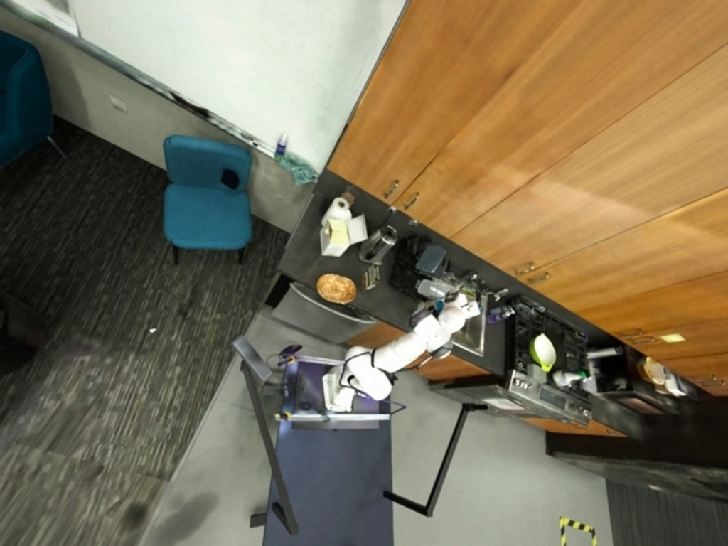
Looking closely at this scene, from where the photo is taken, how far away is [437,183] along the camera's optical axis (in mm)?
1262

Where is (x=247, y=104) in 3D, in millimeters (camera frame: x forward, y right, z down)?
(1707, -658, -950)

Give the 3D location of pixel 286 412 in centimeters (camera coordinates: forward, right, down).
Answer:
(140.1, -35.6, 64.5)

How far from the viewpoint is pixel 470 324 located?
7.259 feet

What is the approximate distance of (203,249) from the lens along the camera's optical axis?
2328mm

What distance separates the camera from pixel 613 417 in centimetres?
235.3

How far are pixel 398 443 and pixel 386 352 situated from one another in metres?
1.576

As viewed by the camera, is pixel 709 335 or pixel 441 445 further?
pixel 441 445

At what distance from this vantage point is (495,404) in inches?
97.08

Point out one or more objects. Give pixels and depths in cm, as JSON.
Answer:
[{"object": "blue chair", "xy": [208, 219], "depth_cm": 197.6}, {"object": "basket", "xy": [345, 298], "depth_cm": 170.4}, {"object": "cabinet door", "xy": [579, 92], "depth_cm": 87.1}]

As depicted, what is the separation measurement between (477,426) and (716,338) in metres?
1.799

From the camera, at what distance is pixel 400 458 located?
2383 millimetres

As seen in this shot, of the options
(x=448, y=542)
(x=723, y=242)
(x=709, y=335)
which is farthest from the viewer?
(x=448, y=542)

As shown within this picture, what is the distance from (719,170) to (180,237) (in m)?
2.407

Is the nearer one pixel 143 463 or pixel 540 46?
pixel 540 46

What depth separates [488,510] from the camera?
254.1 centimetres

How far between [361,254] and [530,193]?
0.972 meters

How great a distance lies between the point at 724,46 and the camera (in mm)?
719
